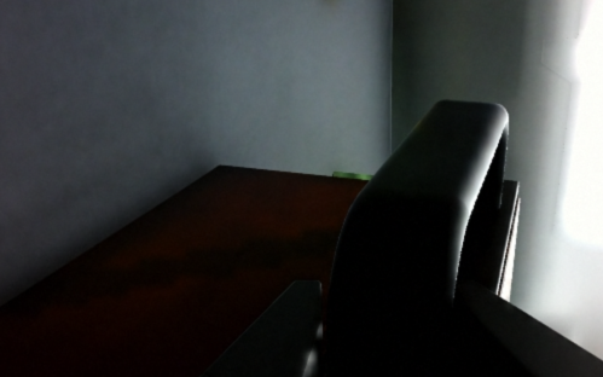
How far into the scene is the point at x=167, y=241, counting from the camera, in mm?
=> 176 millimetres
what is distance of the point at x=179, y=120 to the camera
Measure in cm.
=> 21.2 centimetres
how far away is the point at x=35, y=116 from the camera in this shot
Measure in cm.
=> 15.3 centimetres
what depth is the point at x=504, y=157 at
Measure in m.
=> 0.182 metres
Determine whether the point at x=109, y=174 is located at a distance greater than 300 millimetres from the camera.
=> no
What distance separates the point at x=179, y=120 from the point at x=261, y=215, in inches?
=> 1.7 inches
